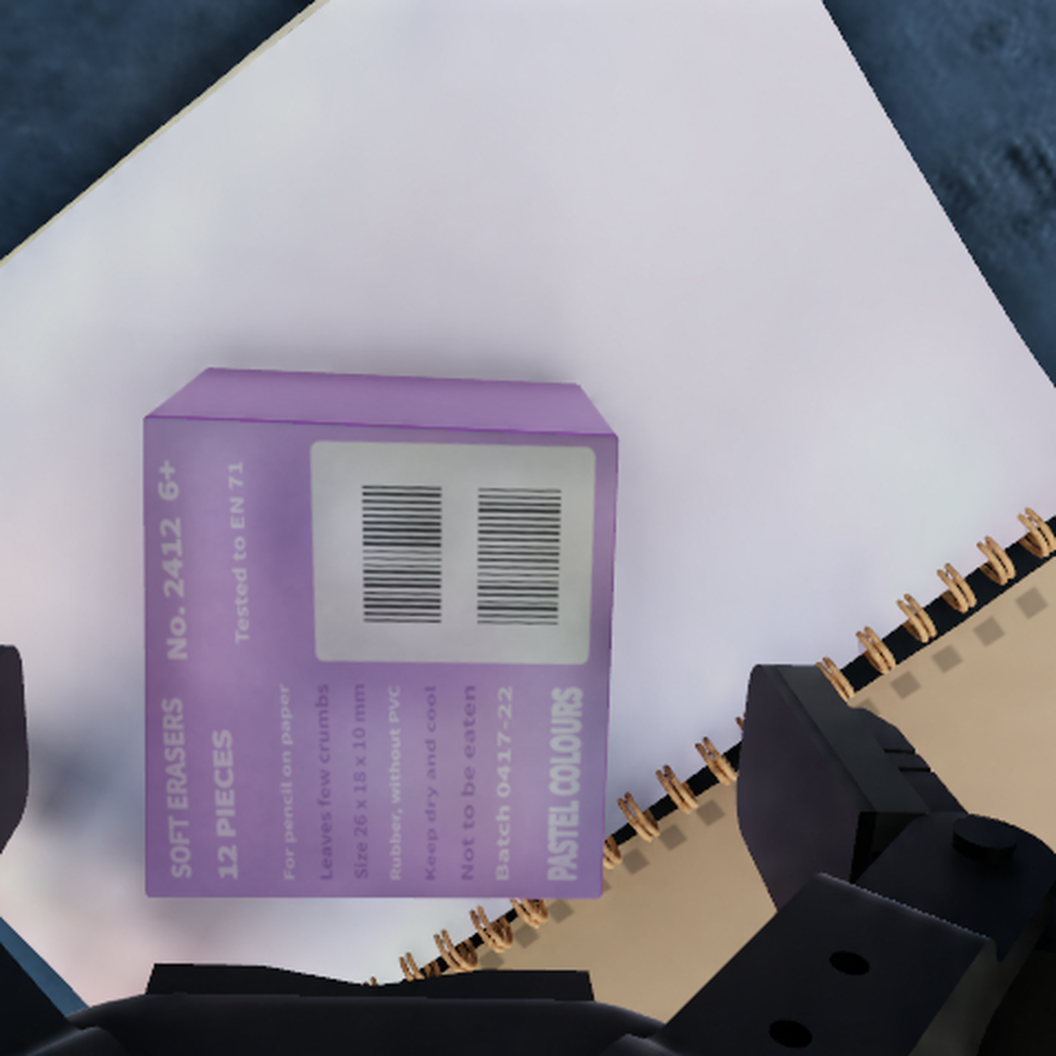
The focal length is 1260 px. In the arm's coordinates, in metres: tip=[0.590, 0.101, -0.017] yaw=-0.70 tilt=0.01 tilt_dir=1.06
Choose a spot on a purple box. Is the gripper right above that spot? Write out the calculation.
Purple box: pixel (346, 599)
Where the gripper would land: (390, 672)
Offset right in the picture ≈ -0.006 m
Offset up in the picture ≈ 0.010 m
Picture right, in the arm's axes = (cos(yaw), sin(yaw)) = (cos(-0.70), sin(-0.70)) = (0.765, -0.644)
Picture up, in the arm's axes = (-sin(yaw), cos(yaw)) = (0.644, 0.765)
Move = offset right · picture right + offset up · picture up = -0.006 · (0.765, -0.644) + 0.010 · (0.644, 0.765) = (0.002, 0.012) m
Target = tip + move = (0.590, 0.101) + (0.002, 0.012) = (0.592, 0.113) m
Distance to move = √(0.002² + 0.012²) = 0.012 m
Lined up (within 0.02 m)? 0.012 < 0.02, so yes
